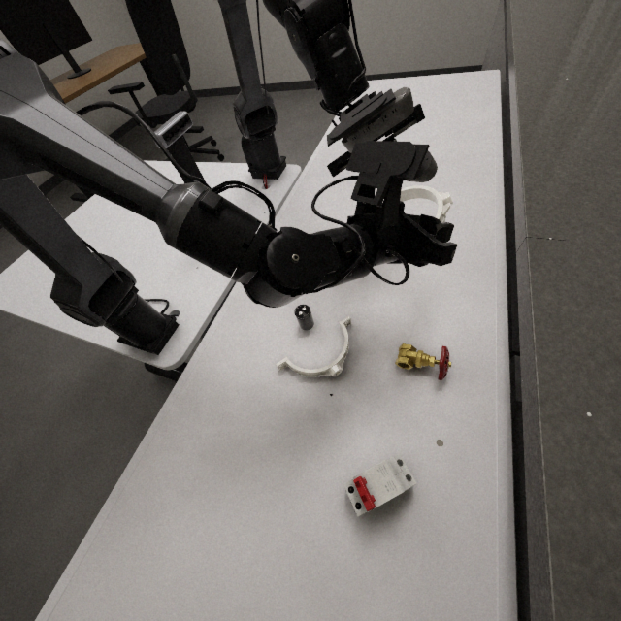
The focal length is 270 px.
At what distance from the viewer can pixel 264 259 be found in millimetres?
221

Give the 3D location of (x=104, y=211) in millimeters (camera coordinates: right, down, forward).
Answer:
(-664, -320, 877)

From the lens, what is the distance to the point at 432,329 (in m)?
0.449

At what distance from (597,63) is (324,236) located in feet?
3.120

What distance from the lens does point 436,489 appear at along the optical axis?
332mm

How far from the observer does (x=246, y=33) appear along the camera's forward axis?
0.531 metres

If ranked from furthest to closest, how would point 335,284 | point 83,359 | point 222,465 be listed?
point 83,359, point 222,465, point 335,284

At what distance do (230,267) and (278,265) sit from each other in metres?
0.040

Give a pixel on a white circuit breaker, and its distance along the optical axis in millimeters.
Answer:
(384,487), 289 millimeters

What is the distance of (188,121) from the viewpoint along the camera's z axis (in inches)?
19.74

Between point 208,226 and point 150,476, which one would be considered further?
point 150,476

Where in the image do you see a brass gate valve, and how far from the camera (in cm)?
(422,359), 39.6 cm

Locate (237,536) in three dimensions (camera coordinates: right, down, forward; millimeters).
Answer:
(-92, 282, 340)

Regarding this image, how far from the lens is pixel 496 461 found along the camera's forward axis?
337mm

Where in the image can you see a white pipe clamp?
(442,203)

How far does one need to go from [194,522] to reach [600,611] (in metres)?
0.401

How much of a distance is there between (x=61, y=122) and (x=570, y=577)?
19.72 inches

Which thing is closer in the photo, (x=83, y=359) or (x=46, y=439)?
(x=46, y=439)

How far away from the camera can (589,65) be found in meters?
0.655

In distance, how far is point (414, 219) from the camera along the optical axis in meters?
0.356
